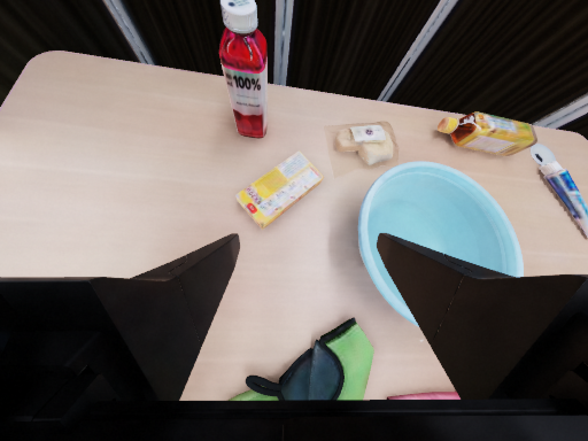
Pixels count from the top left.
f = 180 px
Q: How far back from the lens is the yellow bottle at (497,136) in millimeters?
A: 393
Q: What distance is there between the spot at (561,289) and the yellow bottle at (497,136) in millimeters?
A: 565
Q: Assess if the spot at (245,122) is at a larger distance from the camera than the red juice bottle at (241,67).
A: yes
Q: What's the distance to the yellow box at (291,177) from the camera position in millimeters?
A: 325
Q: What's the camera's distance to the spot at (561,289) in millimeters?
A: 40
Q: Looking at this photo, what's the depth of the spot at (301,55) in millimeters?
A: 694
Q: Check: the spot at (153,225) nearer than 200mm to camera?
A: no
